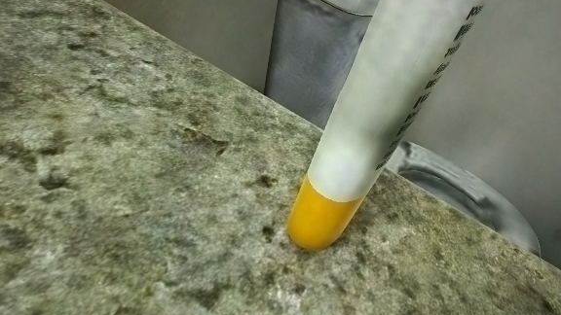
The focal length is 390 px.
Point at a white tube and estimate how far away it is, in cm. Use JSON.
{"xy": [428, 21], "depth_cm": 8.9}
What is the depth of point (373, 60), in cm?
9.9
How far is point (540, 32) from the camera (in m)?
1.093
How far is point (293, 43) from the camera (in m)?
0.748
